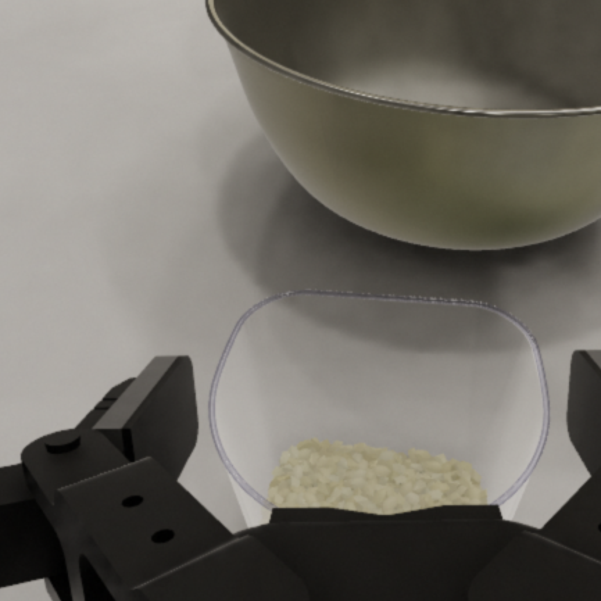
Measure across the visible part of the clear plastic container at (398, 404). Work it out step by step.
Real size ≈ 7.1 cm
Endpoints: (208, 410), (549, 401)
Size in the image = √((549 - 208)² + (410 - 401)²) = 341 px
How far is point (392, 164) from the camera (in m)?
0.22
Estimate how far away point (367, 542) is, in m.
0.08
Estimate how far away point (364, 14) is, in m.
0.36
